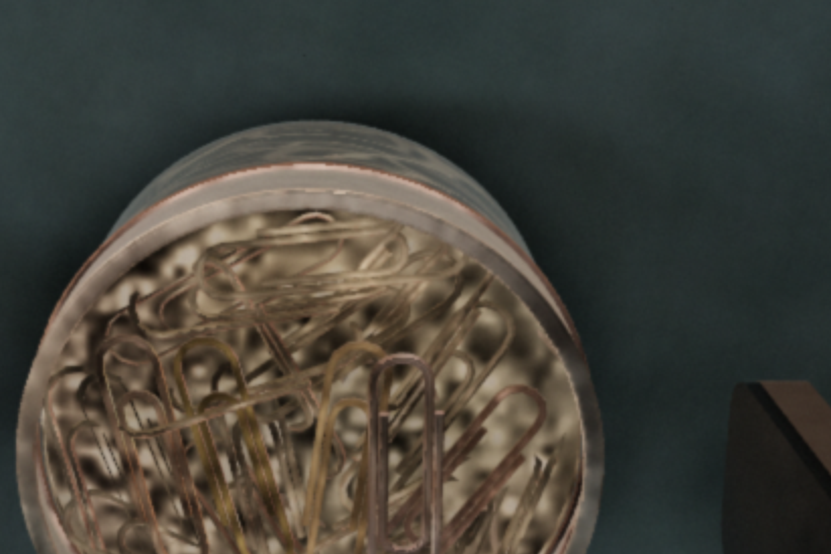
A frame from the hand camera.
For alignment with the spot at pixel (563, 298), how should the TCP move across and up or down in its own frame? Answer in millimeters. You'd move 26mm right and 11mm up.
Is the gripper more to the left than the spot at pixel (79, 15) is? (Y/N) N
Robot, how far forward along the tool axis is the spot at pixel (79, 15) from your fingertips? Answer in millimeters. Looks like 21mm.
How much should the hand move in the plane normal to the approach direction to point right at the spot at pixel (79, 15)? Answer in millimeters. You'd move 32mm left and 45mm up.
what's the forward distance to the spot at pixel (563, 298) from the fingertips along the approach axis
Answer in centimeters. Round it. The spot at pixel (563, 298): 2cm.
